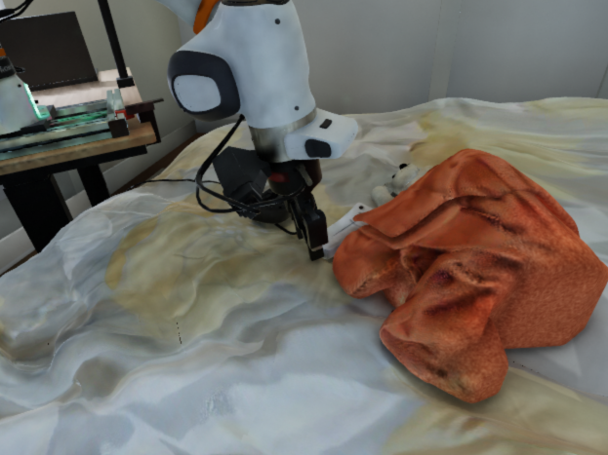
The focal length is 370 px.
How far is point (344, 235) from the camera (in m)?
0.61
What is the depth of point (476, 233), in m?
0.41
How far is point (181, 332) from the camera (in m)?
0.47
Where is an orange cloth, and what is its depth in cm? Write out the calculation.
Location: (512, 249)
Edges: (380, 338), (561, 206)
Apparent span = sqrt((561 - 380)^2 + (338 - 206)^2) = 224 px
Actual span ≈ 24.7 cm
Depth = focal length * actual span / apparent span = 370 * 24.7 / 224 = 40.8 cm
